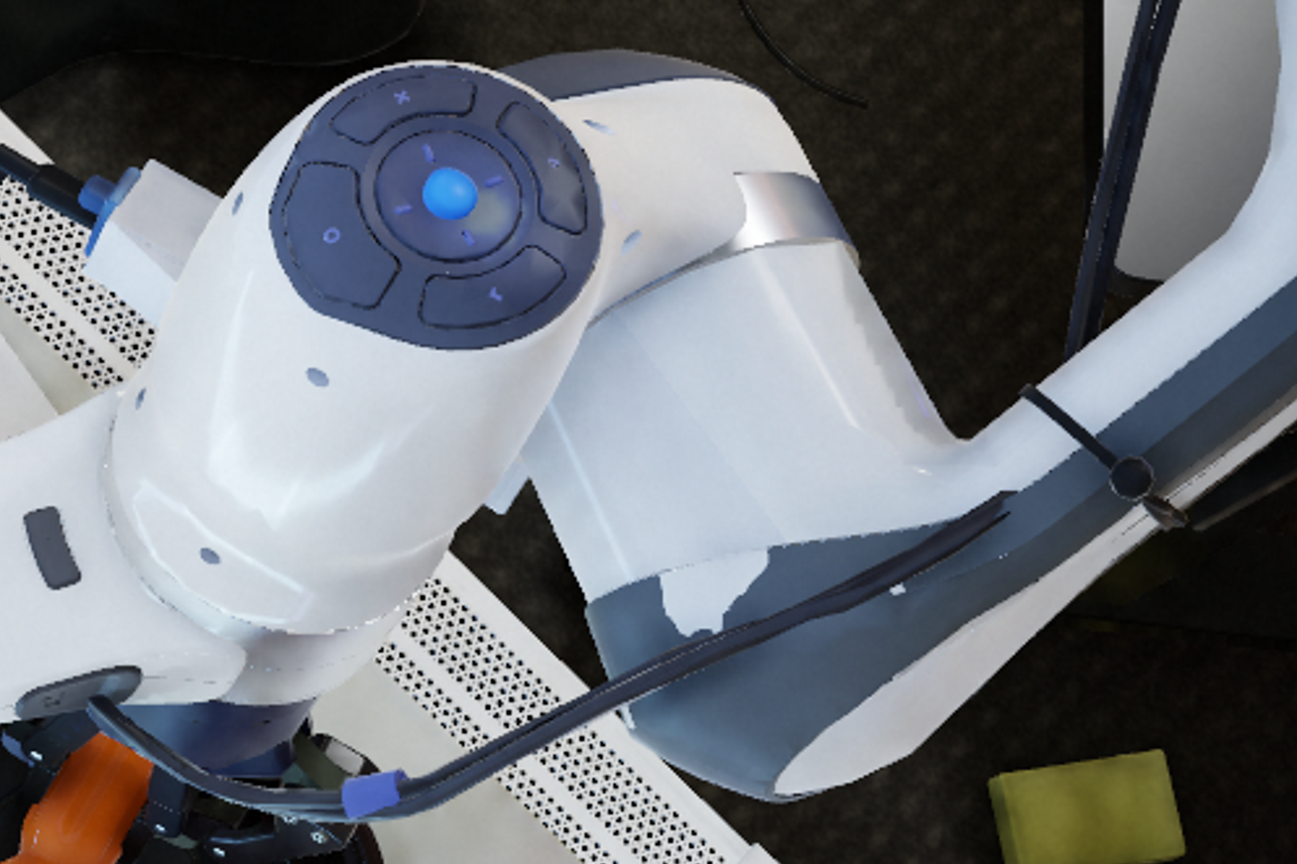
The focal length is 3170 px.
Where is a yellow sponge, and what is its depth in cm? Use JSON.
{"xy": [1068, 831], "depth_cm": 195.6}
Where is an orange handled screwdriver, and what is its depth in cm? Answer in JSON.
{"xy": [53, 839], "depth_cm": 95.3}
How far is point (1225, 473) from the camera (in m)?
0.745
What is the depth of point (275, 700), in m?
0.807
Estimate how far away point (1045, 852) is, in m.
1.948
